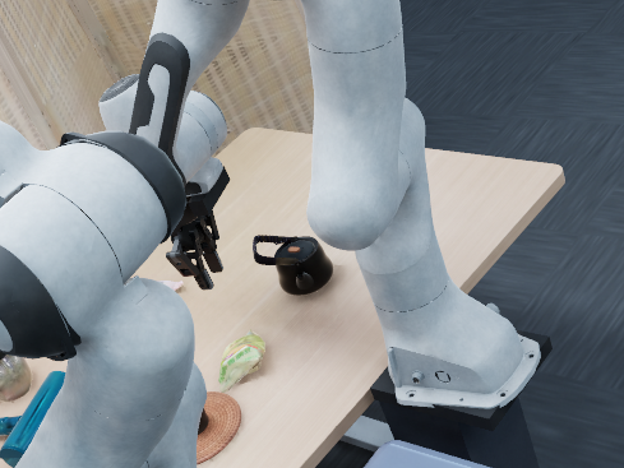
Prompt: Tell me the distance between the camera and the black kettle near x=320, y=270. Tell me briefly.
Response: I'd estimate 1.9 meters.

Prompt: is the black kettle near x=320, y=270 over 0.09 meters wide
Yes or no?
Response: Yes

Prompt: How far is the black kettle near x=320, y=270 to the green snack bag near x=246, y=356? Tell me briefly.
Response: roughly 0.2 meters

Prompt: What distance separates the green snack bag near x=246, y=356 from the camera? Tell me briefly.
Response: 1.8 meters.

